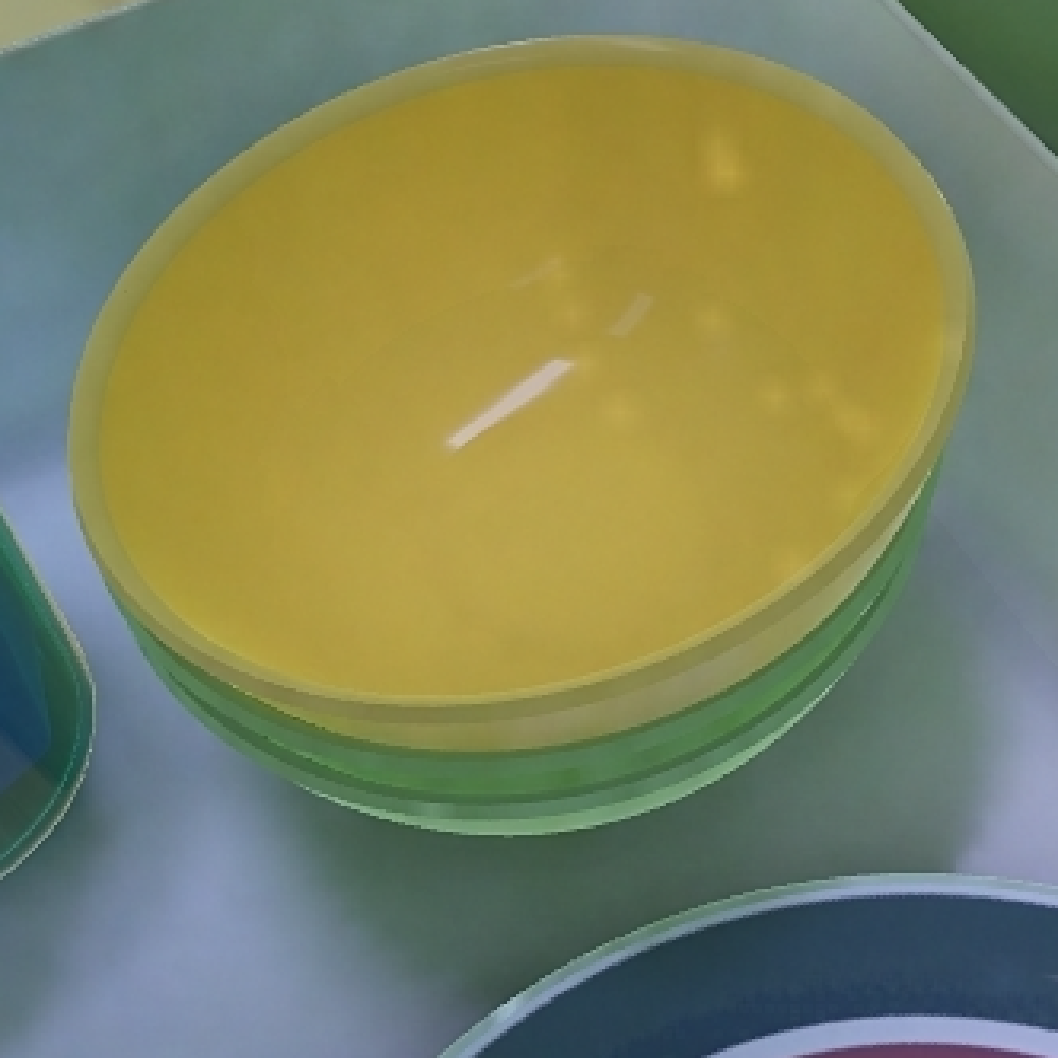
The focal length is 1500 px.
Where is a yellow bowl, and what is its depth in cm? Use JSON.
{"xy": [348, 358], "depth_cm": 23.9}
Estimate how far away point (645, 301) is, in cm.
24.1
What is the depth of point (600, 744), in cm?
17.5
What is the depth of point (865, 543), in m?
0.167
